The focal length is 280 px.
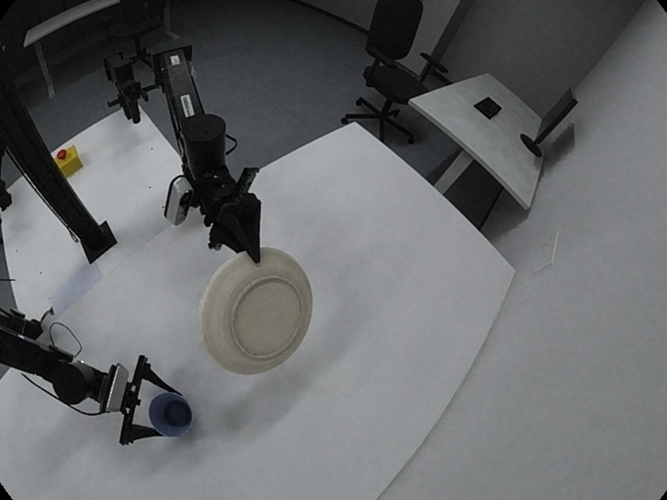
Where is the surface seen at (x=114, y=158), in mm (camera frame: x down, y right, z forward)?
(-295, -708, 683)

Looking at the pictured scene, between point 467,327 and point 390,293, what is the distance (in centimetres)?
25.0

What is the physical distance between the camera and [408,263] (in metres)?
0.737

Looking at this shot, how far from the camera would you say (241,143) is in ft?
5.780

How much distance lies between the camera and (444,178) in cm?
140.3

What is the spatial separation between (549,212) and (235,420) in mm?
1261

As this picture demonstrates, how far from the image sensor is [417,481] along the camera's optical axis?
415 millimetres

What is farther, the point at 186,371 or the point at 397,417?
the point at 397,417

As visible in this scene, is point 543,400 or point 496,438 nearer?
point 543,400

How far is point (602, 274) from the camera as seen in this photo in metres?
0.402

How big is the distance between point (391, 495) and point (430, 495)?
11.5 cm

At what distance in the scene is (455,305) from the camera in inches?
28.14

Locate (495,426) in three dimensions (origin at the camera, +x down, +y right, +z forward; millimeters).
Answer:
(327, 300, 389)

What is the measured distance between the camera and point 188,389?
467 millimetres

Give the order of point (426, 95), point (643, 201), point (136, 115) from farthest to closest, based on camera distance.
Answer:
point (426, 95) > point (136, 115) > point (643, 201)

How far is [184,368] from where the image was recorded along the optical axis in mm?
484

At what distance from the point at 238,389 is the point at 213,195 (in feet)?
1.254

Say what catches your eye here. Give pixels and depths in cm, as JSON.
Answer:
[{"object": "beige plate", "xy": [241, 300], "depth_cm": 34.4}, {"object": "blue cup", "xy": [176, 417], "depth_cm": 41.8}]
